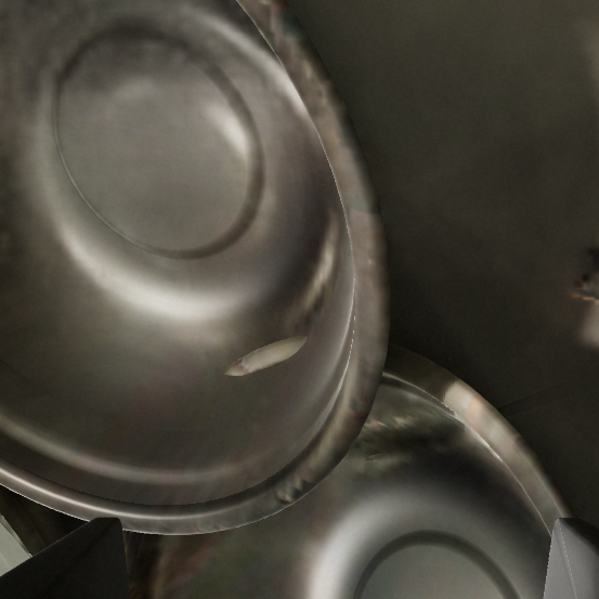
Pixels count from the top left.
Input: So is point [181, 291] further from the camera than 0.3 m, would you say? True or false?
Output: False.
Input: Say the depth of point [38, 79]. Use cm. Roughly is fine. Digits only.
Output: 20
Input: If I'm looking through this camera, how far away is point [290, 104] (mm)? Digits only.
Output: 171
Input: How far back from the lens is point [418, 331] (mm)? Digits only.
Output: 192
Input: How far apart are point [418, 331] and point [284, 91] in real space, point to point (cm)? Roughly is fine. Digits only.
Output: 7
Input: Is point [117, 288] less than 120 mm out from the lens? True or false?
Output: False.
